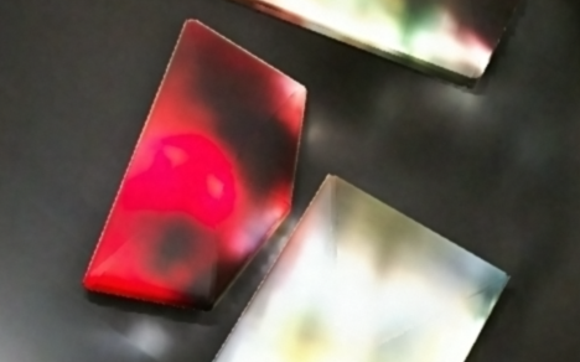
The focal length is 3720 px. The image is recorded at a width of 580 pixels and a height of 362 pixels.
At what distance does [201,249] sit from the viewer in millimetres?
632

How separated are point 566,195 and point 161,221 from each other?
7.8 centimetres

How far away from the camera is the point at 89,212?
0.638 metres

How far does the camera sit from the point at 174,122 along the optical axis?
64.8 centimetres

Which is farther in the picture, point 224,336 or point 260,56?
point 260,56

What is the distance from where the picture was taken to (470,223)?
2.149 ft

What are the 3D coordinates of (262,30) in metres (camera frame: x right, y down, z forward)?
(-0.005, -0.027, 0.672)

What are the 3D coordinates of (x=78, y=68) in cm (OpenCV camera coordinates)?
(-3.7, -2.0, 65.7)

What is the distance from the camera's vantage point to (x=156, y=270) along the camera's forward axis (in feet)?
2.059

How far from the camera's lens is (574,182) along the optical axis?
2.186 feet

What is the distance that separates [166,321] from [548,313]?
69mm

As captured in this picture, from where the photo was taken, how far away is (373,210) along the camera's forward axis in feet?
2.125

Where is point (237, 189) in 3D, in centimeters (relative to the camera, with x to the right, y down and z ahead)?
(-0.9, 0.1, 64.2)

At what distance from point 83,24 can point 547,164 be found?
0.285 ft

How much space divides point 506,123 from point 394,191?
1.12 inches

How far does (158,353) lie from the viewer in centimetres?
62.2

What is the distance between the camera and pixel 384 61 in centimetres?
67.4

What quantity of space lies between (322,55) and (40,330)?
8.5cm
